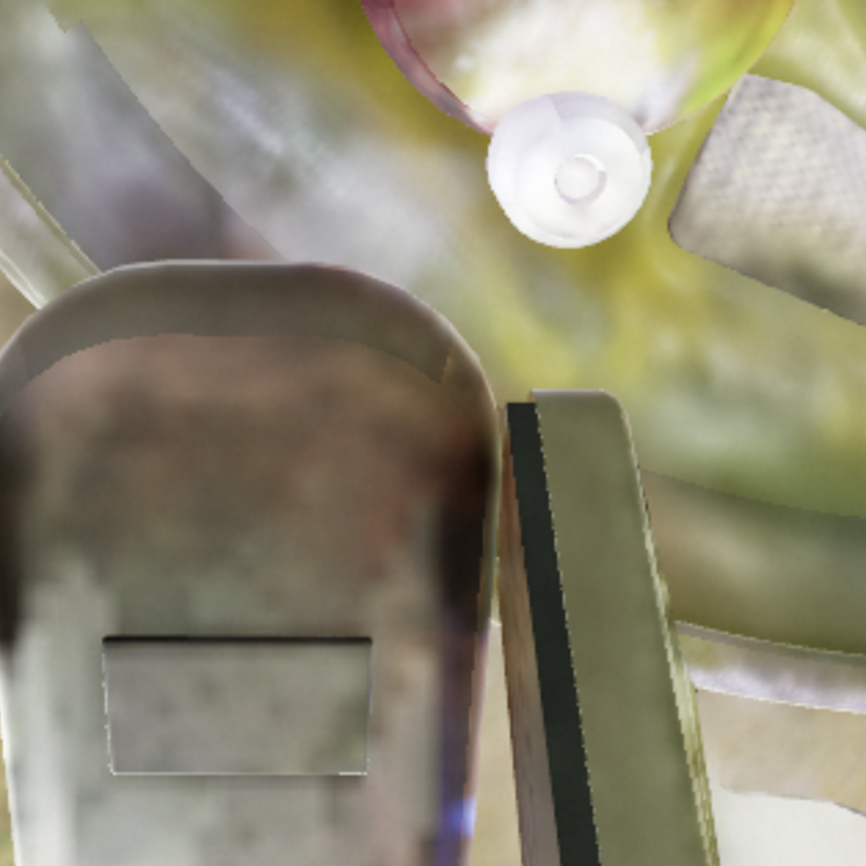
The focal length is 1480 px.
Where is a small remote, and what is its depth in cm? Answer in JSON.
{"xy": [274, 464], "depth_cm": 9.6}
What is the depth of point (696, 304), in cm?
17.1
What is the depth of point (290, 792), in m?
0.11
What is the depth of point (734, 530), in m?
0.17
